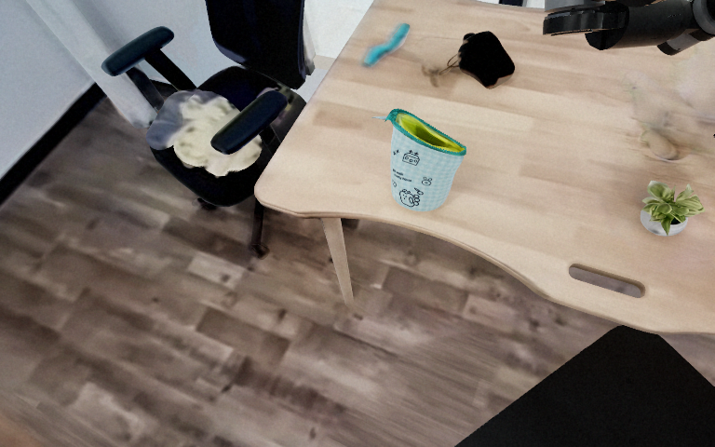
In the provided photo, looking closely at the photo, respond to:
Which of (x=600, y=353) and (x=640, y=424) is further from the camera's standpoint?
(x=600, y=353)

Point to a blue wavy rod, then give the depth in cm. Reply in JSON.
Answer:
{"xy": [397, 43], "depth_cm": 106.7}

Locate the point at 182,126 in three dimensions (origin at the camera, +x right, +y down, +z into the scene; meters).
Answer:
(-0.590, -0.329, 1.399)

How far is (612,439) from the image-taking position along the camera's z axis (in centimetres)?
88.3

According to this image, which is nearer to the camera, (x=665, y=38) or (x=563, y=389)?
(x=665, y=38)

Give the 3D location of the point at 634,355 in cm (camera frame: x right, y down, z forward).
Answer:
(64.0, 30.4, 95.6)

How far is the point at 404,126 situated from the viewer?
71.4cm

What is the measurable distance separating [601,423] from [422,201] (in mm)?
637

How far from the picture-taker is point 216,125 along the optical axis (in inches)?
52.60

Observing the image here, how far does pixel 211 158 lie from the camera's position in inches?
51.31

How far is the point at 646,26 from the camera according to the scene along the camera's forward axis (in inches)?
22.71

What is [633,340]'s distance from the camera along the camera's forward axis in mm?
972

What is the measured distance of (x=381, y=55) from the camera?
1.053 metres

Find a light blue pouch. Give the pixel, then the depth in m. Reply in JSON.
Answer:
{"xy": [421, 142], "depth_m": 0.681}

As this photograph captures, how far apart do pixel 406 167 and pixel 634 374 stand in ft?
2.377

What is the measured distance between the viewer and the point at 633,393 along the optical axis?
3.014ft

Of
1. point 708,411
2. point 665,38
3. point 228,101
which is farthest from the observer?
point 228,101

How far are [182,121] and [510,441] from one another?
1.344m

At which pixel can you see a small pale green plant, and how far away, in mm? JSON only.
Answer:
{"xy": [654, 213], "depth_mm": 672}

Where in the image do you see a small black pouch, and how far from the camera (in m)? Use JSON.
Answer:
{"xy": [478, 49], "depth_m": 0.921}

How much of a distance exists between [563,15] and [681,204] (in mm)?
378
